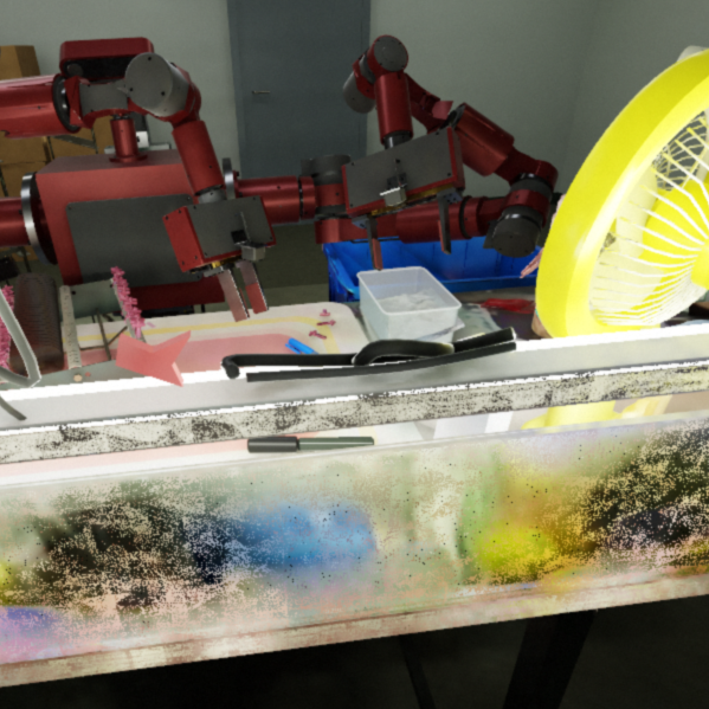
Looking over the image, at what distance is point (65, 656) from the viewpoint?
0.381 m

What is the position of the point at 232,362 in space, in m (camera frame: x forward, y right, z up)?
(0.310, -0.072, -0.005)

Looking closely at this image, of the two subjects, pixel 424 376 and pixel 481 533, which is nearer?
pixel 424 376

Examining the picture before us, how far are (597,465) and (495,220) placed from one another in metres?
0.608

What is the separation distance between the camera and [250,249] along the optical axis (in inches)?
28.12

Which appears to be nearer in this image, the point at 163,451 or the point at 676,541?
the point at 676,541

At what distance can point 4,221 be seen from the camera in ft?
3.113

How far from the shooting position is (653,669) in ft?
4.549

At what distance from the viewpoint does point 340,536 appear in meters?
0.379

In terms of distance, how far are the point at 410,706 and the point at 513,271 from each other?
3.339ft

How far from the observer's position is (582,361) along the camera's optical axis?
0.359m

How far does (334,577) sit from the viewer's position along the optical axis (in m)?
0.398

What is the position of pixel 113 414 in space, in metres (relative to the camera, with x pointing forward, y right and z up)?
(0.295, -0.139, -0.034)

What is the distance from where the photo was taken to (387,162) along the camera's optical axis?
784 millimetres

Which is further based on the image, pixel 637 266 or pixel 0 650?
pixel 637 266

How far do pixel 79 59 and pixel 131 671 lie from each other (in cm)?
133.8

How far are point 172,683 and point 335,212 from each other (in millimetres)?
1162
